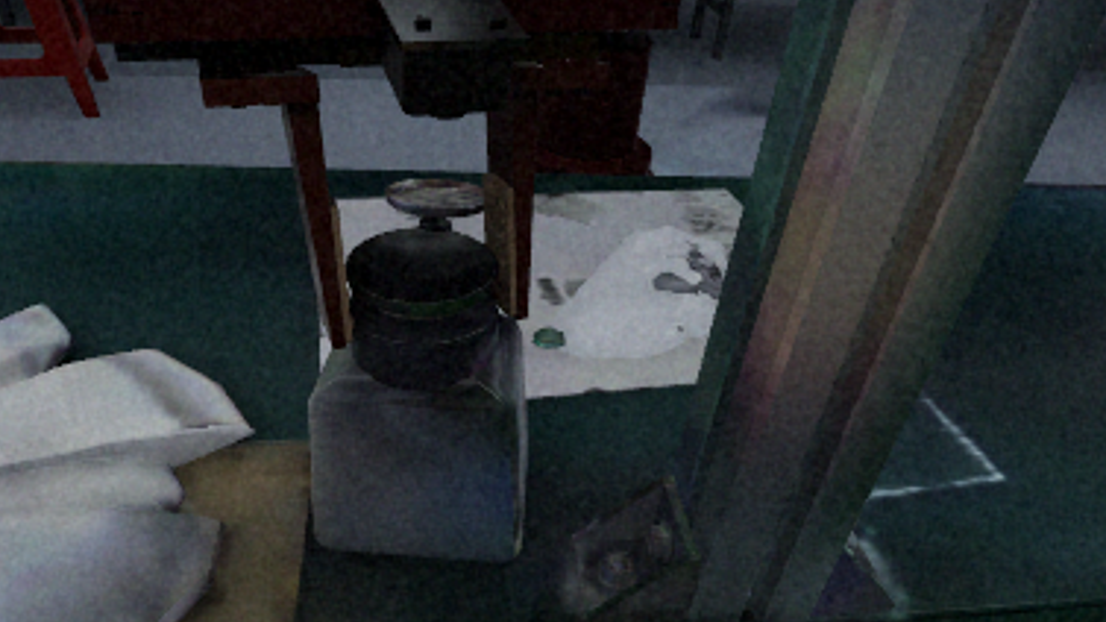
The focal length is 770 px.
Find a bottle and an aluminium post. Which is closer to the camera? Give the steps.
Bottle: pixel (464, 503), depth ≈ 24.3 cm
Aluminium post: pixel (987, 48), depth ≈ 15.1 cm
Comparison: 15.1 < 24.3
Closer: aluminium post
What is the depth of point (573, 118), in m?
0.682
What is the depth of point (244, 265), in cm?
40.3
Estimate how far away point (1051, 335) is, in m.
0.414
